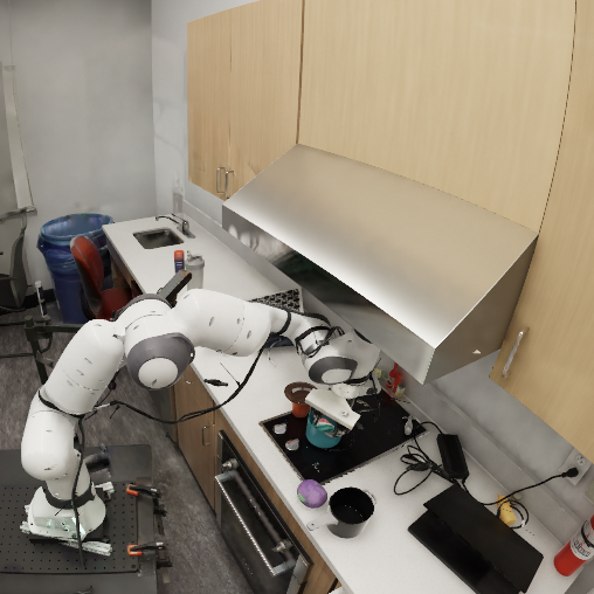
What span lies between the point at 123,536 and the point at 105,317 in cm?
170.9

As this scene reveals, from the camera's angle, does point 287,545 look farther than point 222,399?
No

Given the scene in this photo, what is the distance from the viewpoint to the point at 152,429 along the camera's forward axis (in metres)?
2.345

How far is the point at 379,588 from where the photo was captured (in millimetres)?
858

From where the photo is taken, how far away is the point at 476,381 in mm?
1260

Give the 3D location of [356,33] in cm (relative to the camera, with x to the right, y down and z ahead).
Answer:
(16.3, -63.0, 91.3)

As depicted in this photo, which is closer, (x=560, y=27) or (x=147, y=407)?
(x=560, y=27)

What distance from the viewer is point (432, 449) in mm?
1291

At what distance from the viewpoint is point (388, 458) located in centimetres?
124.2

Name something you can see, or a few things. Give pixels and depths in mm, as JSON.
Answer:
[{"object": "black laptop", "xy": [481, 558], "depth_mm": 927}, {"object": "oven door", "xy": [236, 513], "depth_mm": 1314}]

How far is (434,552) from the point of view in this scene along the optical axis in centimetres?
94.3

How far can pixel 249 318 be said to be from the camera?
31.59 inches

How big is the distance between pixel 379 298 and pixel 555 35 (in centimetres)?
56.0

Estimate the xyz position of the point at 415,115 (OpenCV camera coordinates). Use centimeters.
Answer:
(25.9, -38.3, 84.8)

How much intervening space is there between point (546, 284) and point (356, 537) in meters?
0.753

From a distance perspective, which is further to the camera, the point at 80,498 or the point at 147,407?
the point at 147,407

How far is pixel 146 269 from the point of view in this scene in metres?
2.221

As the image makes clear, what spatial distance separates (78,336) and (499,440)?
1.193 m
